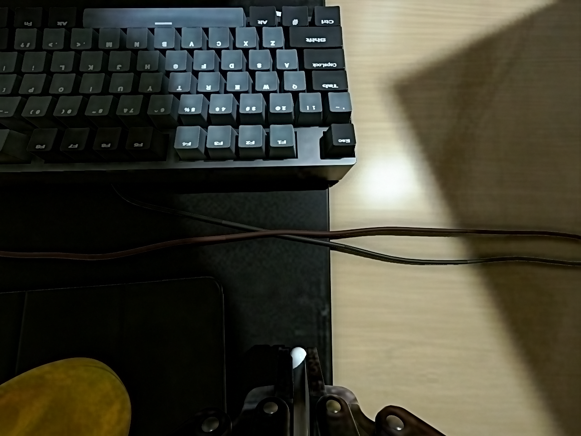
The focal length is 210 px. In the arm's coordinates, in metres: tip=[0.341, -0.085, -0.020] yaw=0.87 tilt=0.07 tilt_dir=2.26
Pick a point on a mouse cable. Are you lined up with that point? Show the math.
Mouse cable: at (486, 232)
Going straight down, the gripper lands at: (295, 339)
Gap right in the image: about 0.143 m
Gap up in the image: about 0.075 m
Image right, in the arm's axes = (cos(yaw), sin(yaw)) = (cos(0.87), sin(0.87)) = (0.645, 0.764)
Image up, in the arm's axes = (-sin(yaw), cos(yaw)) = (-0.764, 0.645)
Move = gap right * image right + gap up * image up = 0.143 * (0.645, 0.764) + 0.075 * (-0.764, 0.645) = (0.035, 0.158) m
New position = tip + move = (0.341, -0.085) + (0.035, 0.158) = (0.376, 0.073) m
Distance to move = sqrt(0.035^2 + 0.158^2) = 0.162 m
Lined up (within 0.02 m)? 0.162 >= 0.02, so no
